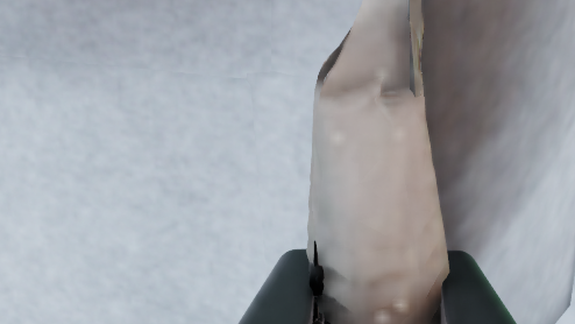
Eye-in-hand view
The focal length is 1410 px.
how far away is the spot at pixel column 284, row 57 from the camera in this shot
Reply in plain English.
The depth is 29.8 centimetres.

Which of the spot at pixel column 149, row 26 or the spot at pixel column 288, row 279 is the shorter distance from the camera? Reply in plain English.
The spot at pixel column 288, row 279 is closer.

How far back from the lens is the spot at pixel column 154, row 62? Reply in plain English.
Roughly 30.8 centimetres.

Say which is nearer to the lens: the spot at pixel column 410, row 319 or the spot at pixel column 214, row 61. Reply in plain English.
It's the spot at pixel column 410, row 319.

Find the distance between the spot at pixel column 154, row 62 and the spot at pixel column 288, row 279. Reply in plain English.
18.5 centimetres or so.

